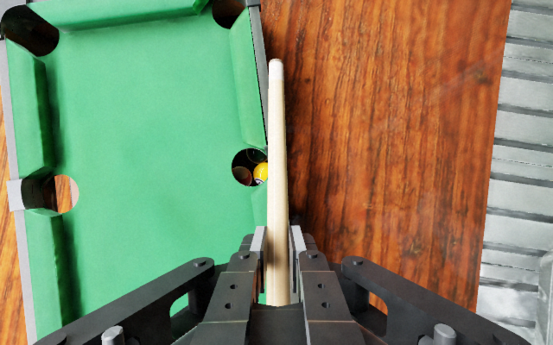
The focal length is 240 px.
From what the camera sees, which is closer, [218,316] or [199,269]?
[218,316]

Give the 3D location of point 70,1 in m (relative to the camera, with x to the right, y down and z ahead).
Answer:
(-0.176, -0.147, 0.208)

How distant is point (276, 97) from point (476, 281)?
0.305m

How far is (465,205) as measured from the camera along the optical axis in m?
0.276

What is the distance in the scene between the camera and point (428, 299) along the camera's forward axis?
7.8 centimetres

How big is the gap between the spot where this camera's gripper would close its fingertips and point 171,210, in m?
0.121

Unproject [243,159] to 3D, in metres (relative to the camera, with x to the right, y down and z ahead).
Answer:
(-0.037, -0.015, 0.267)

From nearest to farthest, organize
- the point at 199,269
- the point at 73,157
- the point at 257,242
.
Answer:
the point at 199,269
the point at 257,242
the point at 73,157

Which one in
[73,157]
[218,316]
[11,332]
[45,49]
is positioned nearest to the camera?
[218,316]

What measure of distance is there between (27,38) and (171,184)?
197 mm

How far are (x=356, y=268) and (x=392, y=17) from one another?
305 mm

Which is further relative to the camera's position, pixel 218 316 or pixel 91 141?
pixel 91 141

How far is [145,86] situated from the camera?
0.223 metres

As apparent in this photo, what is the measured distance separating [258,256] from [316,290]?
4.6 cm

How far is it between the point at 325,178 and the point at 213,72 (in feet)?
0.527

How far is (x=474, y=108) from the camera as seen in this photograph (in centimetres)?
28.0

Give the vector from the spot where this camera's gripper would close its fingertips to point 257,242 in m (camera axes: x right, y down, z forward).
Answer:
(-0.011, -0.008, -0.022)

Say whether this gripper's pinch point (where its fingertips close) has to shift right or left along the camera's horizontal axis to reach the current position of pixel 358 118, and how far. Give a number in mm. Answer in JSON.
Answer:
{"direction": "right", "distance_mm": 93}

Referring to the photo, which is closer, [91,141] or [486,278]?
[91,141]

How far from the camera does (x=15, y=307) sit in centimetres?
27.6

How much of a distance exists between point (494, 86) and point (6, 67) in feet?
1.608

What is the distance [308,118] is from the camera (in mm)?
280

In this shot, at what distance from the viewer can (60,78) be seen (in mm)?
224

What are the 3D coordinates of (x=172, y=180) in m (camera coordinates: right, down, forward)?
(-0.094, 0.007, 0.220)

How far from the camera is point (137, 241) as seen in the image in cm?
21.9

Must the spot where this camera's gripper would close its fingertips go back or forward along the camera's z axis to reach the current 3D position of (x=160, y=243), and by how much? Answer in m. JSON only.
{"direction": "forward", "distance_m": 0.072}

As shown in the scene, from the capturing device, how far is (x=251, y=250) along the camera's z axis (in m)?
0.117
